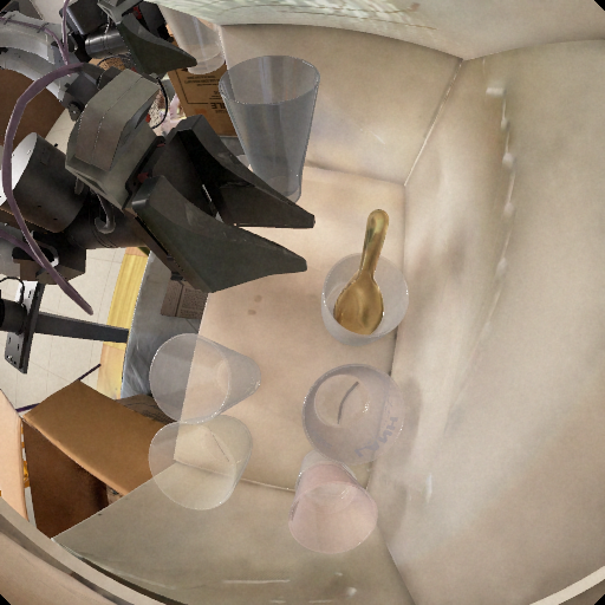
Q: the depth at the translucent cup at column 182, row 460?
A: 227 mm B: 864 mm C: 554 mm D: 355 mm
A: A
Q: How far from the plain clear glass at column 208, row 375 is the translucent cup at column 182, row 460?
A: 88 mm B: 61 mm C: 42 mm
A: A
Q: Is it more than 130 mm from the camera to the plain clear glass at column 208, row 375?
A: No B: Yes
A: B
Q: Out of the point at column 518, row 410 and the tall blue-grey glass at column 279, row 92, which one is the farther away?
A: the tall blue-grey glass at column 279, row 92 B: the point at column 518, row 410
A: A
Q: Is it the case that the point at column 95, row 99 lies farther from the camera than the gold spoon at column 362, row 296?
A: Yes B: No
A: B
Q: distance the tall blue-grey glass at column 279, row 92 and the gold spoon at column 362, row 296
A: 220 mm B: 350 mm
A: A
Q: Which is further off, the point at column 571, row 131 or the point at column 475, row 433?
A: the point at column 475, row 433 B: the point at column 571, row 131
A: A
